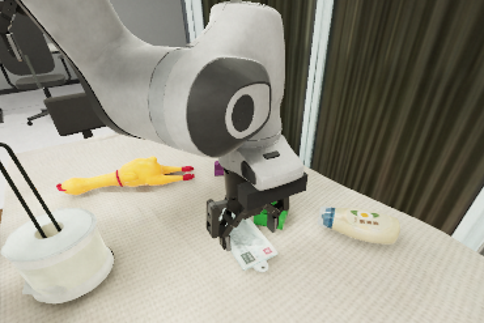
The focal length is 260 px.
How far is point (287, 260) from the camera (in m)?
0.478
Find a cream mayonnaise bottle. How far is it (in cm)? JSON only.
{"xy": [356, 226], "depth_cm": 49.4}
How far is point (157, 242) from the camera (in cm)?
52.2
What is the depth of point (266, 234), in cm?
53.4
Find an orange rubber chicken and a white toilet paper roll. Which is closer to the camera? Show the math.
Orange rubber chicken: at (135, 171), depth ≈ 64.8 cm
White toilet paper roll: at (47, 267), depth ≈ 37.3 cm
Compare the depths: 37.3 < 64.8
Answer: white toilet paper roll
